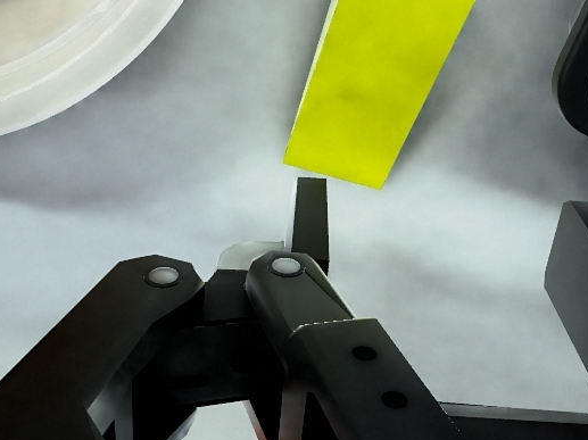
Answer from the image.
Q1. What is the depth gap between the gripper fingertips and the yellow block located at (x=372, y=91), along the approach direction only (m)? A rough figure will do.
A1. 0.04 meters

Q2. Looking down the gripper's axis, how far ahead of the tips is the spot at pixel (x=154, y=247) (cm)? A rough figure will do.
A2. 6 centimeters

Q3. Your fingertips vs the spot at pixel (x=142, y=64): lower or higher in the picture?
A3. lower

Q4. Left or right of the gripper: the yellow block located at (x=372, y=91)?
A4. left

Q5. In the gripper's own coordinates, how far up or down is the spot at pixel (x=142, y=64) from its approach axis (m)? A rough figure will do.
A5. up by 0.02 meters

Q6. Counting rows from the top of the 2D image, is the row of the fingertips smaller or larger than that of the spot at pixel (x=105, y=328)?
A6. smaller

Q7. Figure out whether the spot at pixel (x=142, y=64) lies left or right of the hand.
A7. left

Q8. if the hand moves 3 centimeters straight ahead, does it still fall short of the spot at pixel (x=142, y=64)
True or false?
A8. true

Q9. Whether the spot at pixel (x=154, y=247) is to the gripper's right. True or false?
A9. false

